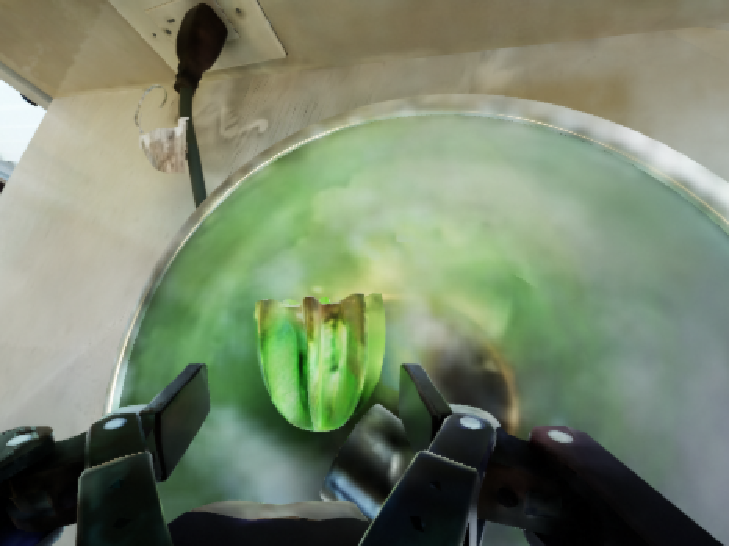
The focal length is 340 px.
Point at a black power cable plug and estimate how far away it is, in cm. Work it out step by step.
Location: (199, 35)
Edge pixels: (185, 87), (211, 7)
Apparent size = sqrt((211 - 185)^2 + (87 - 7)^2) = 84 px
Actual size: about 5.7 cm
Depth = focal length * actual size / apparent size = 340 * 5.7 / 84 = 23.1 cm
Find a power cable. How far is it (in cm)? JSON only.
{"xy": [185, 96], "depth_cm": 22.3}
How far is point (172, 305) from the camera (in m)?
0.145
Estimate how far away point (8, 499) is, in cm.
8.1
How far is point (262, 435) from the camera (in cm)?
16.3
